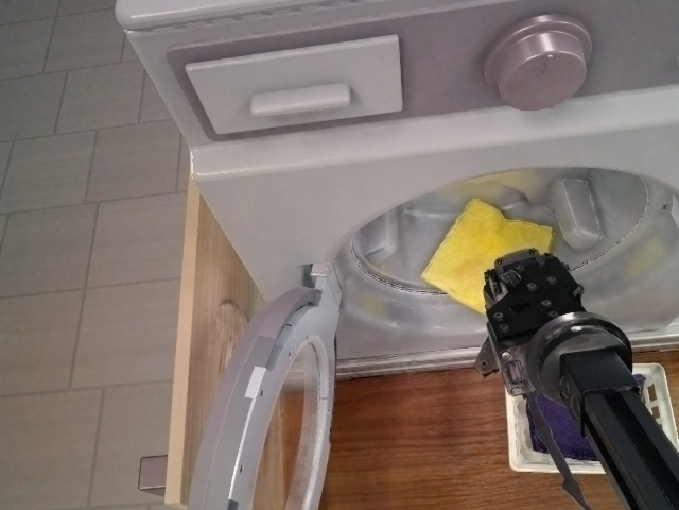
Give me the range from the camera to the white basket at pixel (523, 426). Answer in cm.
62
Which is further off, the washing machine door at pixel (283, 340) or the washing machine dial at pixel (520, 67)?
washing machine door
Say the depth of the washing machine soap drawer at pixel (256, 101). Answer in cm.
30
distance from camera to the spot at (501, 409) in cm?
63
how far away is the spot at (589, 175) from the camera in this shot
Answer in cm.
54
camera to the spot at (337, 336) distance pls
Answer in cm.
57
